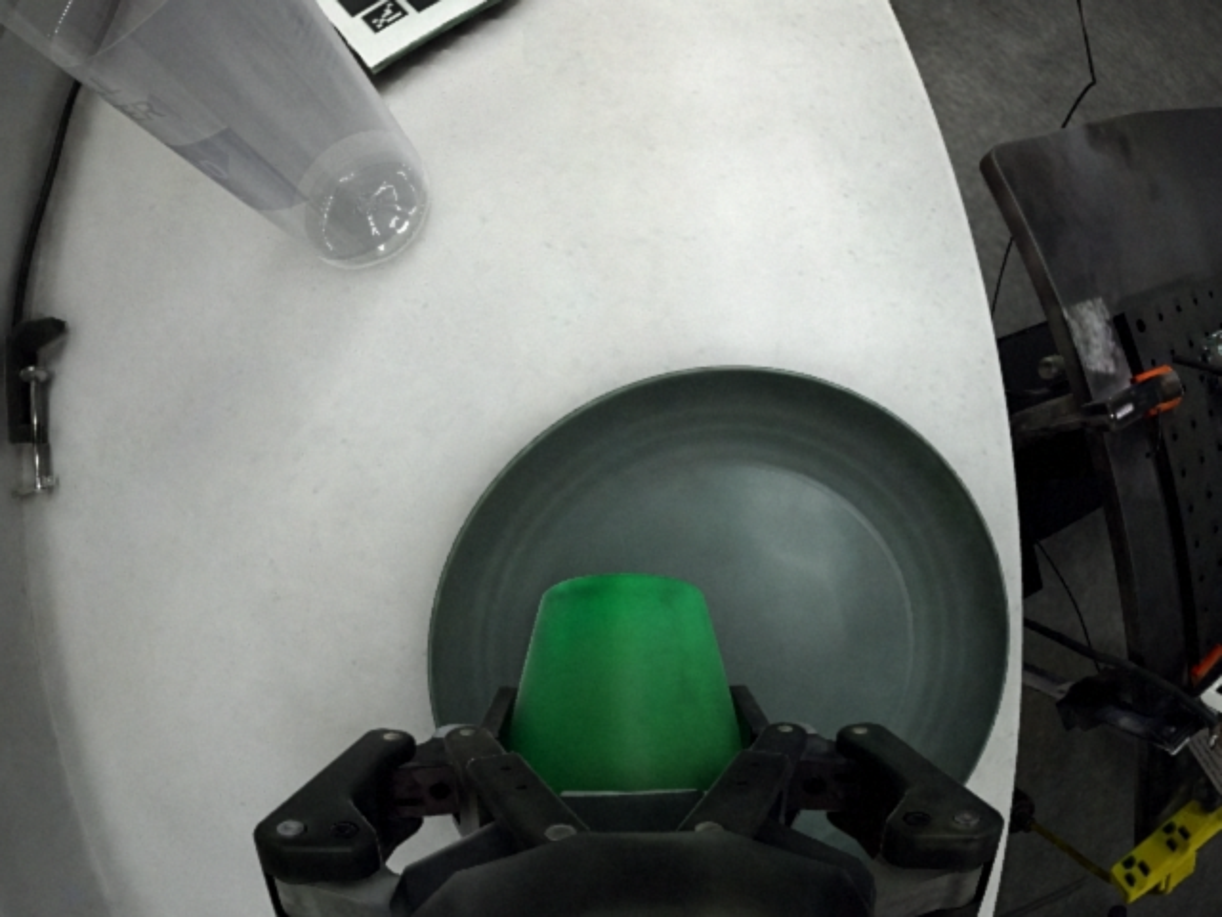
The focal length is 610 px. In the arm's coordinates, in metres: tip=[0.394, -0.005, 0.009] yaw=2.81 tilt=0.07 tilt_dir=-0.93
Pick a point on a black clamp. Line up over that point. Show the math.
Black clamp: pixel (25, 377)
Going straight down, the gripper lands at: (624, 700)
Offset right in the picture ≈ -0.396 m
Offset up in the picture ≈ 0.144 m
Picture right, in the arm's axes = (cos(yaw), sin(yaw)) = (cos(2.81), sin(2.81)) = (-0.946, 0.326)
Picture up, in the arm's axes = (-sin(yaw), cos(yaw)) = (-0.326, -0.946)
Move = offset right × picture right + offset up × picture up = -0.396 × (-0.946, 0.326) + 0.144 × (-0.326, -0.946) = (0.328, -0.265) m
New position = tip + move = (0.394, -0.005) + (0.328, -0.265) = (0.722, -0.270) m
Length of the move = √(0.328² + (-0.265)²) = 0.422 m
Lined up before moving (within 0.02 m)? 0.422 ≥ 0.02, so no
